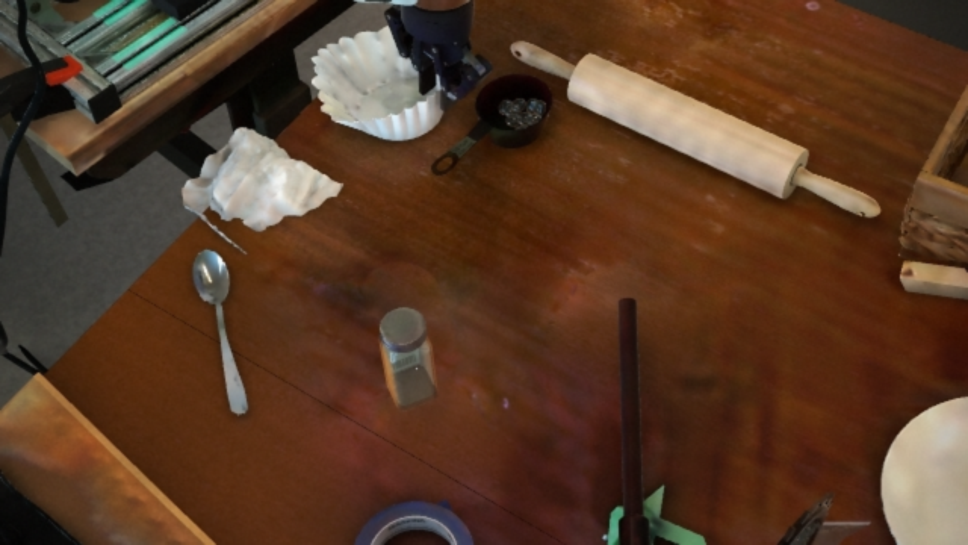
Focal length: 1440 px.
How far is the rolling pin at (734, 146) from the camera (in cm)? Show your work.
True size ≈ 44.9 cm
Opposite edges: (512, 43), (879, 213)
Size in the image = √((879 − 512)² + (213 − 43)²) = 404 px
Depth = focal length × true size ÷ size in the image = 1440 × 44.9 ÷ 404 = 160.0 cm
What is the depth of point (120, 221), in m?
2.549
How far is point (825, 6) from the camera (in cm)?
169.4
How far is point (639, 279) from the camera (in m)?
1.472
